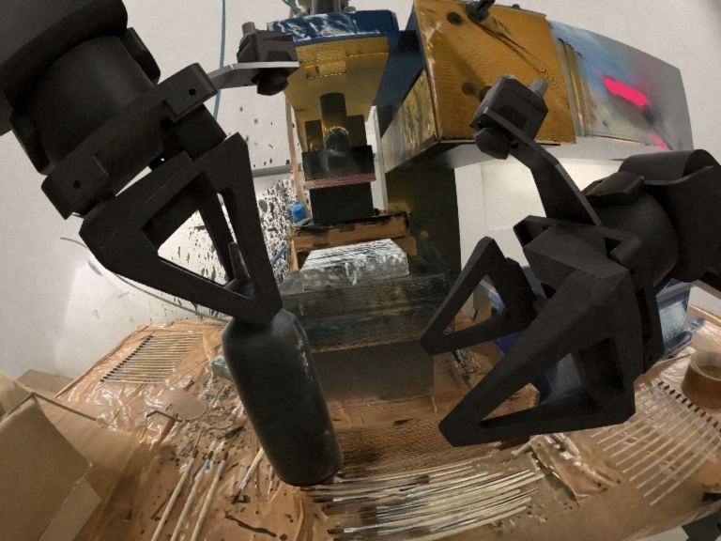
which farther the black ink bottle at pixel (275, 366) or the brush at pixel (436, 502): the brush
more distant of the surface at (440, 517) / the surface at (360, 115): the surface at (360, 115)
d(the surface at (636, 138), the black ink bottle at pixel (275, 366)): 15 in
camera range to the white stained block at pixel (326, 272): 10 in
Distance (the surface at (360, 115), the white stained block at pixel (326, 272)): 9 in
which nearer the surface at (223, 168) or the surface at (632, 290): the surface at (632, 290)
